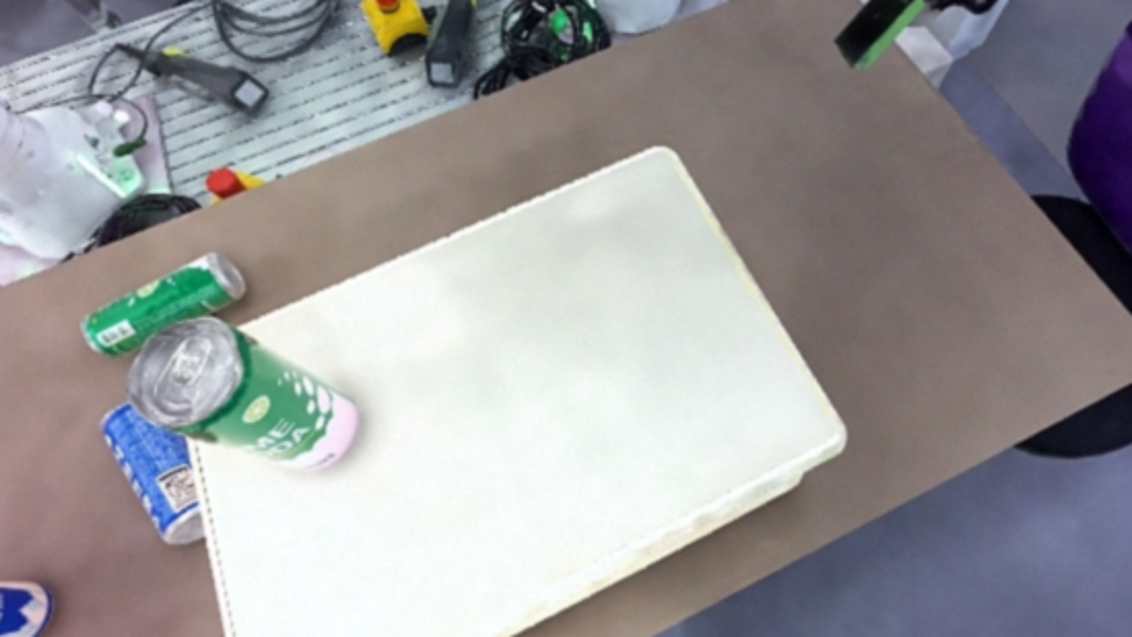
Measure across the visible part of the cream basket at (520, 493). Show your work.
Physical size ≈ 37.2 cm
Opposite edges: (212, 566), (756, 284)
Size in the image = √((756 - 212)² + (566 - 284)²) = 613 px
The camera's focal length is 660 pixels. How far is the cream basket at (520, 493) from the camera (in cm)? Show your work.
Distance from the camera = focal length × physical size / size in the image = 660 × 37.2 / 613 = 40.1 cm
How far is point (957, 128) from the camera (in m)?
0.737
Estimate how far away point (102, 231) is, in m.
0.832
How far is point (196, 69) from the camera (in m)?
0.939
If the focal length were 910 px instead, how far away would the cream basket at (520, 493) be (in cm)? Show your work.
Distance from the camera = focal length × physical size / size in the image = 910 × 37.2 / 613 = 55.2 cm
